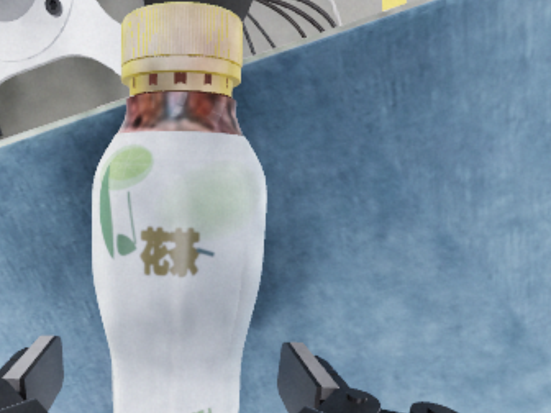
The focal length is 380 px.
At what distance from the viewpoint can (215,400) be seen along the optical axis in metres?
0.13

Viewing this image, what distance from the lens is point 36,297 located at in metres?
0.16

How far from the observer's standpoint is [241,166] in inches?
4.89

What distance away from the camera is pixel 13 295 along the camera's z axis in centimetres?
15.3

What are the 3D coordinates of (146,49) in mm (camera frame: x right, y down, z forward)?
(-40, -42, 118)

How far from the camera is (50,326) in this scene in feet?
0.52

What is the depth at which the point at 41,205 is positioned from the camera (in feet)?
0.51

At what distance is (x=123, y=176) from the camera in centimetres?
11.2

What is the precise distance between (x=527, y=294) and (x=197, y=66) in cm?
18.8

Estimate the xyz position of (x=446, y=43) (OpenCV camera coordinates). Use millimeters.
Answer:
(56, -55, 192)

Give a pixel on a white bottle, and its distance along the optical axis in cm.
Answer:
(186, 218), 11.0 cm

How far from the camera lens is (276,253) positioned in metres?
0.18

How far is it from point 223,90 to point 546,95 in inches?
5.45
